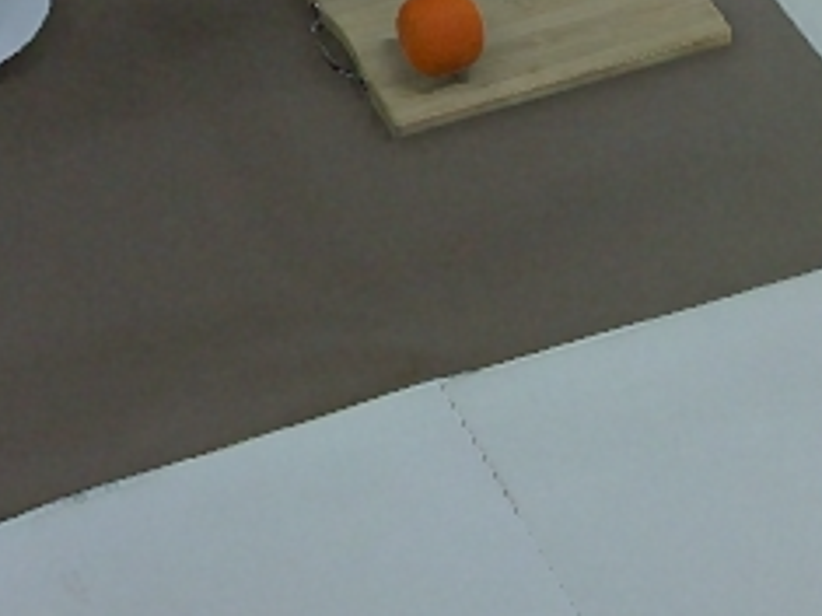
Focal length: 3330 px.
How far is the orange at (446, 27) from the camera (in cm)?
282.7
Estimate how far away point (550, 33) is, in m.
2.90
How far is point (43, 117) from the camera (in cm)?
279.1
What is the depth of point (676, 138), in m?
2.83
